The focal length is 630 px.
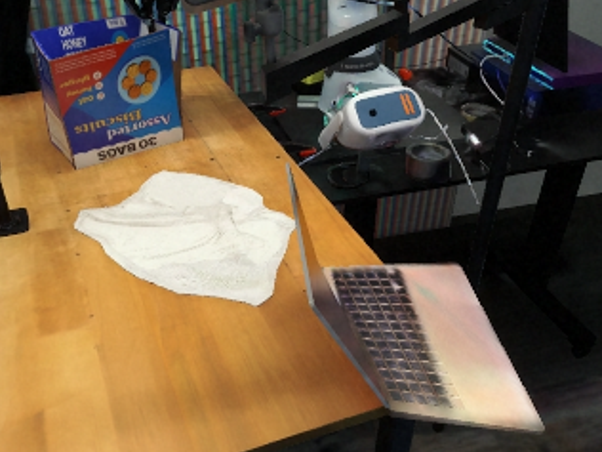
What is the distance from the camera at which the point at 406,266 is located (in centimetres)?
97.0

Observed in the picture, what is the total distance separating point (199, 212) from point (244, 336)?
0.32 metres

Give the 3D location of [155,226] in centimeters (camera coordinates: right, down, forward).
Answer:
(-24.9, 0.0, 106.4)

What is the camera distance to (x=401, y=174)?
140.6 centimetres

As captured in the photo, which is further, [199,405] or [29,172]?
[29,172]

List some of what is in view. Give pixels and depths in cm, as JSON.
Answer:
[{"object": "white towel", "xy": [237, 252], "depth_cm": 100.4}, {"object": "snack box", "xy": [128, 107], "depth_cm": 123.6}, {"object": "white vr headset", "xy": [391, 121], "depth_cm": 122.2}, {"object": "laptop", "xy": [378, 309], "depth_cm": 88.1}, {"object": "tape roll", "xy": [431, 166], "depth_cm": 135.3}]

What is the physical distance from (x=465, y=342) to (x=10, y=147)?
100.8 cm

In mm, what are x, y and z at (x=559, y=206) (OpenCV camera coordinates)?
(775, -56, 1950)

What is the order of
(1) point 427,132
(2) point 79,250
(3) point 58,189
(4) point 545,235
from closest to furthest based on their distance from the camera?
(2) point 79,250 → (3) point 58,189 → (1) point 427,132 → (4) point 545,235

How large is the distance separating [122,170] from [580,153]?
1.03 meters

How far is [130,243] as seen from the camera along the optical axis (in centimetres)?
102.0

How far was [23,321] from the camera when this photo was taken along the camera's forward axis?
0.87 m

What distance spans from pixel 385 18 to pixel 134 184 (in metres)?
0.60

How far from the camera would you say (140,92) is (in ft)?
4.06

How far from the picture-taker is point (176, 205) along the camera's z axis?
1.12 meters

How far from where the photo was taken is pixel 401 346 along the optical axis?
32.49 inches

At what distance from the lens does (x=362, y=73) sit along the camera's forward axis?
1.47 meters

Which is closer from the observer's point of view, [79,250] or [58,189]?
[79,250]
